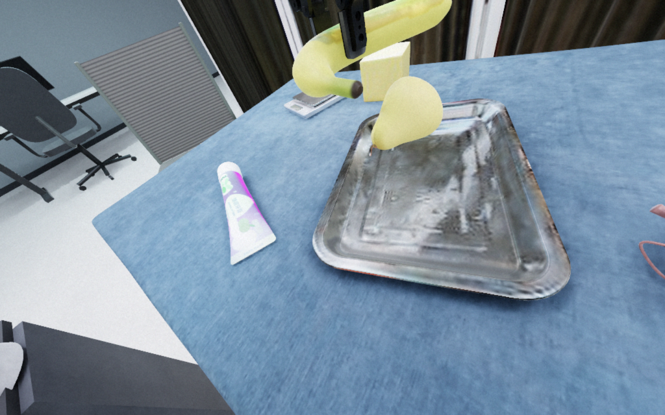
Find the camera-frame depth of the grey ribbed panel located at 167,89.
112.5 cm
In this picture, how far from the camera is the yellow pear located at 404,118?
25.8 cm
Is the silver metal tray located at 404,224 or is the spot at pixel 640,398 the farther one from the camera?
the silver metal tray located at 404,224
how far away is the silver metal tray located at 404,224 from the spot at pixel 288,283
12.3 cm
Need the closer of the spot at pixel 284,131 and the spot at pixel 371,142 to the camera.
the spot at pixel 371,142
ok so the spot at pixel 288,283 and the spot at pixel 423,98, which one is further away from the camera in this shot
the spot at pixel 423,98
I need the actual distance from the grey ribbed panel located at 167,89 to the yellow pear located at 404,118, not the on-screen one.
135.6 cm
